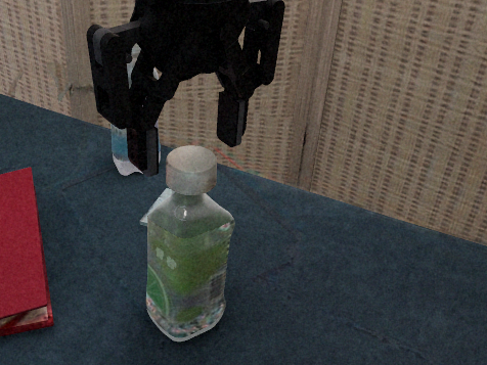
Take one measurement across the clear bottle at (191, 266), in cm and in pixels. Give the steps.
True size ≈ 6.6 cm
Opposite edges: (147, 263), (225, 270)
Size in pixels = √((225 − 147)² + (270 − 263)²) = 78 px
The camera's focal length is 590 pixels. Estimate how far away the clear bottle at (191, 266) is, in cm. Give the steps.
Distance from the camera = focal length × true size / size in pixels = 590 × 6.6 / 78 = 49.9 cm
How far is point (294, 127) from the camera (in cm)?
134.0
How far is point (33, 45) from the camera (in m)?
1.24
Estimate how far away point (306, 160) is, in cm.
138.8
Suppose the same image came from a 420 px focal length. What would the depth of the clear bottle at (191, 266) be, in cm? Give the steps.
Distance from the camera = focal length × true size / size in pixels = 420 × 6.6 / 78 = 35.5 cm
